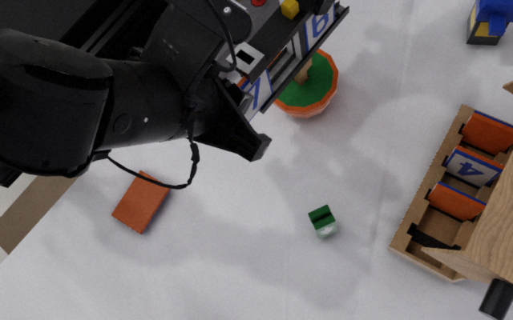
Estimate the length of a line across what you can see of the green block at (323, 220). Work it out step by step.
Physical size: about 2.4 cm
Opposite edges: (313, 226), (333, 216)
Size in pixels = sqrt((333 - 313)^2 + (226 - 216)^2) = 22 px
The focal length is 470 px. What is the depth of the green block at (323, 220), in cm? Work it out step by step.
Distance = focal length * physical size / size in pixels = 470 * 2.4 / 22 = 51.3 cm
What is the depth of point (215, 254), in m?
0.577
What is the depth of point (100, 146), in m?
0.275
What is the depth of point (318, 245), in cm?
55.8
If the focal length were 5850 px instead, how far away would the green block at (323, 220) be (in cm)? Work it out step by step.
Distance = focal length * physical size / size in pixels = 5850 * 2.4 / 22 = 638.2 cm
